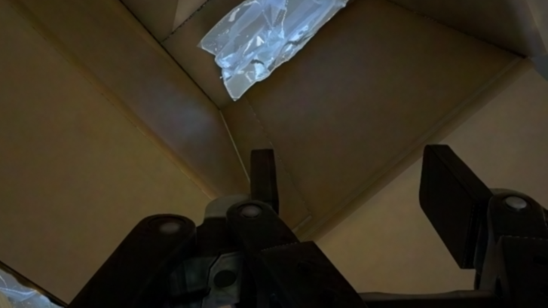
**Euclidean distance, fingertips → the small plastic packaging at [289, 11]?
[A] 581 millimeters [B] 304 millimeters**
[B]

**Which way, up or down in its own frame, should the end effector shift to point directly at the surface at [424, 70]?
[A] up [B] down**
[B]

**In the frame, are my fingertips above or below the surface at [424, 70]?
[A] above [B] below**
[B]

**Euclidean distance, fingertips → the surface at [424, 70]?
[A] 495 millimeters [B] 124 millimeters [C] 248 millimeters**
[C]

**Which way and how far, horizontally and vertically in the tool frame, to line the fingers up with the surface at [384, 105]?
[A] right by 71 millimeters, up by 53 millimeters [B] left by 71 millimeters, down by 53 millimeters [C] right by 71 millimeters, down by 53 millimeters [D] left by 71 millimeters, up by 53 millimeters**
[C]

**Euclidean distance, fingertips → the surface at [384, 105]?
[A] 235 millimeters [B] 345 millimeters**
[A]

